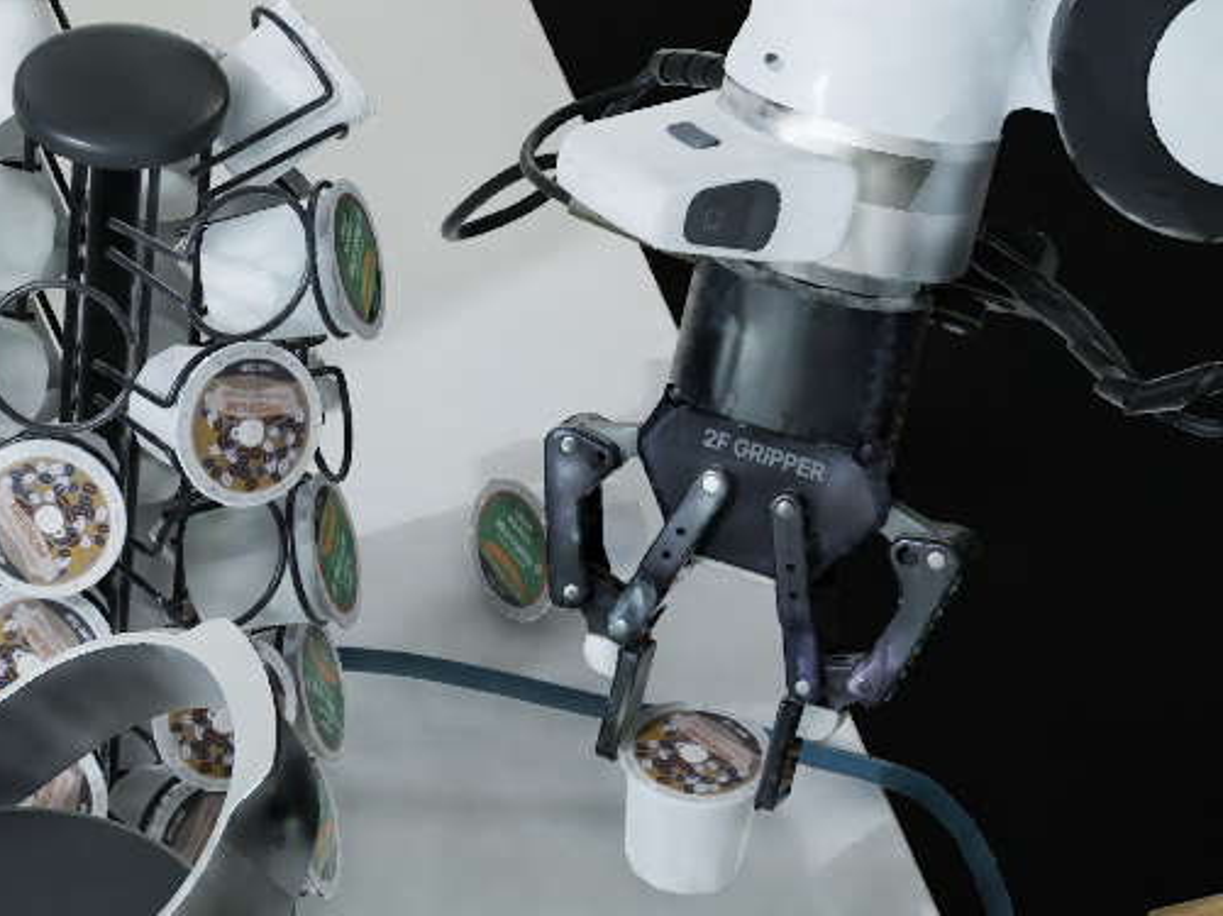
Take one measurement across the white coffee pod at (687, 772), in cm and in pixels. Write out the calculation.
Actual span ≈ 6.1 cm
Edges: (662, 888), (703, 701)
Apparent span = √((703 - 662)² + (888 - 701)²) = 191 px
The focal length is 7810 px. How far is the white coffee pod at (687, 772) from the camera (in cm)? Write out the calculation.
Depth = focal length · actual span / apparent span = 7810 · 6.1 / 191 = 249.4 cm
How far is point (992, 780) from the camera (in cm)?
394.9
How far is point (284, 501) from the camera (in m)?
2.46
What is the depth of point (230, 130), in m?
2.40
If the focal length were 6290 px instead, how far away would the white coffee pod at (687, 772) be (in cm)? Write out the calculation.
Depth = focal length · actual span / apparent span = 6290 · 6.1 / 191 = 200.9 cm
